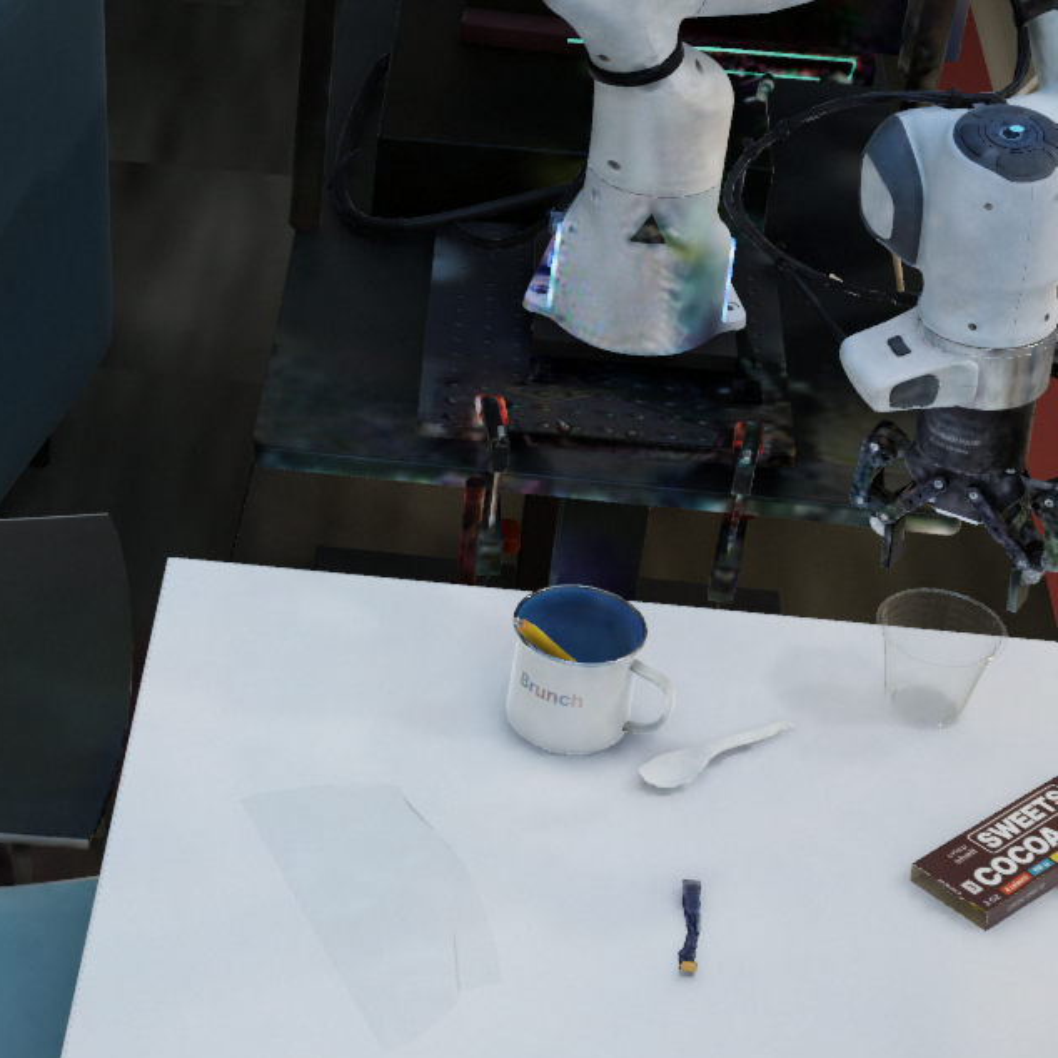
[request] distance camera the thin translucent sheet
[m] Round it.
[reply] 1.9 m
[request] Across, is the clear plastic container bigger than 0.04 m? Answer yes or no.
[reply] Yes
